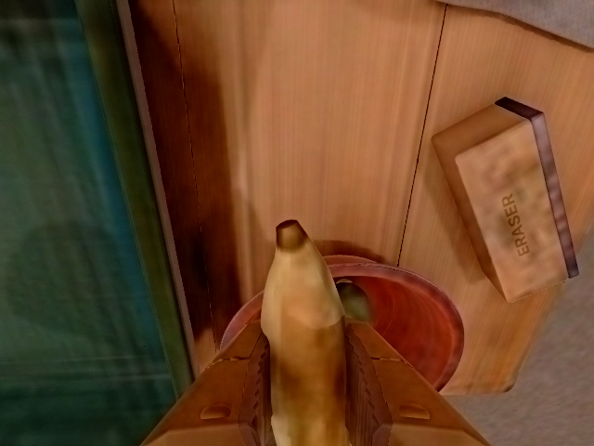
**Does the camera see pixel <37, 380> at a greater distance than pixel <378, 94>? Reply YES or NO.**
YES

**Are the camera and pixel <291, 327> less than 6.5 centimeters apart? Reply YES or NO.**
NO

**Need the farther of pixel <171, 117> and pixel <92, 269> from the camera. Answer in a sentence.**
Comparing pixel <171, 117> with pixel <92, 269>, the object at greater depth is pixel <92, 269>.

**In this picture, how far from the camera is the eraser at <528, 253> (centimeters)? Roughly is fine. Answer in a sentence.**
The distance from the camera to the eraser at <528, 253> comes out to 25 centimeters.

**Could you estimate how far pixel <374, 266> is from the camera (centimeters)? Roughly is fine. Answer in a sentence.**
The distance between the lens and pixel <374, 266> is 22 centimeters.

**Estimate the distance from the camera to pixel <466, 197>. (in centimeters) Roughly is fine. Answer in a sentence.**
Pixel <466, 197> appears at a camera distance of 23 centimeters.

